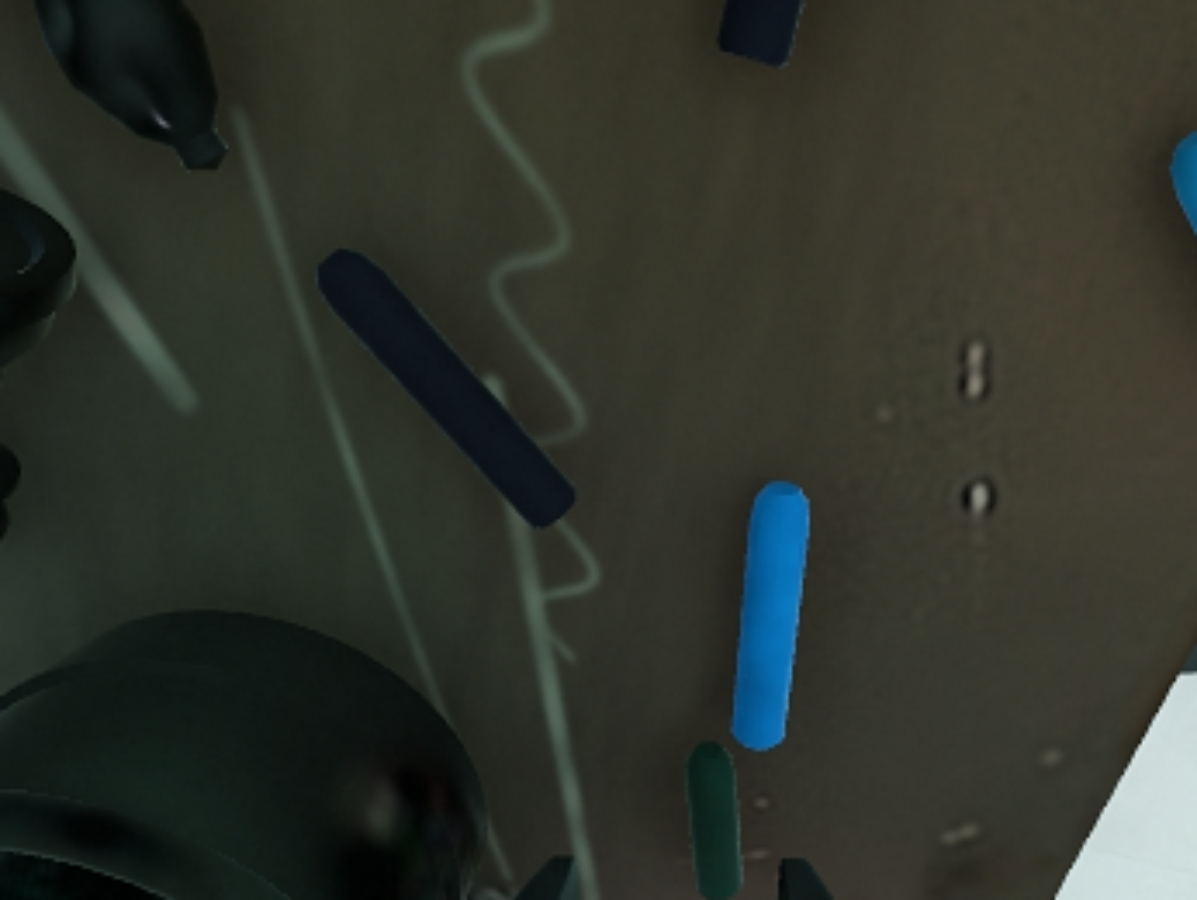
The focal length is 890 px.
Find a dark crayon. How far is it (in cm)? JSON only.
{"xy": [458, 396], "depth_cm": 9.0}
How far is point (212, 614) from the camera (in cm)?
10.9
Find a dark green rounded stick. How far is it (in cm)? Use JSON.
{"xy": [721, 877], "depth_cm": 12.0}
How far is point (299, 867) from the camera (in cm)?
8.9
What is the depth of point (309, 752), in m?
0.098
